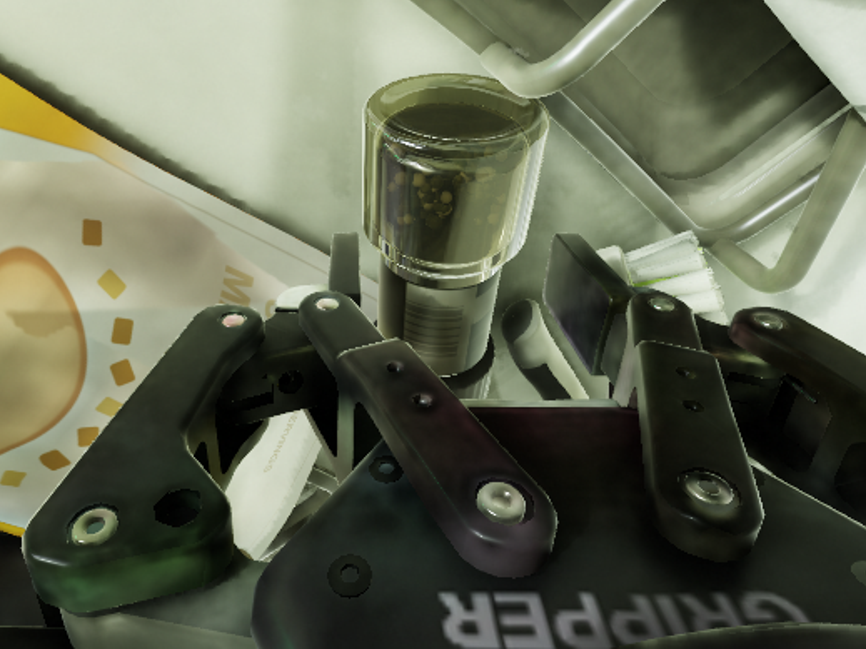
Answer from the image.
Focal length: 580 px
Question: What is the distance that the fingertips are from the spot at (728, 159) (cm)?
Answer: 10.2

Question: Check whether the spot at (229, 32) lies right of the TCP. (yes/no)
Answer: No.

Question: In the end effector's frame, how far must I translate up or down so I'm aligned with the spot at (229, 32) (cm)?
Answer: up: 6.1

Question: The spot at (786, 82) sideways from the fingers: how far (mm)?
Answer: right: 107

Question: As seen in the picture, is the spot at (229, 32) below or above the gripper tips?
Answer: Above.

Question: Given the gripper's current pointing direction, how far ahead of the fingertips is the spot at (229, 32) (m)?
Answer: 0.009

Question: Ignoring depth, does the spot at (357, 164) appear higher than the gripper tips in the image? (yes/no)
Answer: Yes.

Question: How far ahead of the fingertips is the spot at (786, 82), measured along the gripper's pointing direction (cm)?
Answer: 3.0

